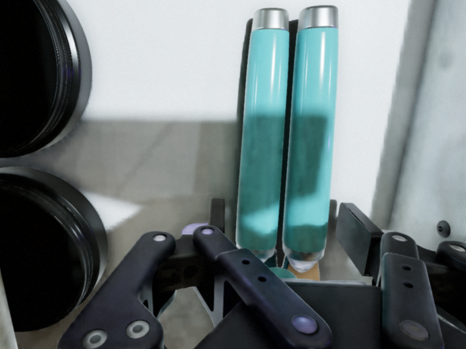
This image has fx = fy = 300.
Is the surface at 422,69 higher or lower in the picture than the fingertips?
higher

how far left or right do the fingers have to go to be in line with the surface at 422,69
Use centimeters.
right: 6.9 cm

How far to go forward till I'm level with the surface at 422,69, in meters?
approximately 0.006 m

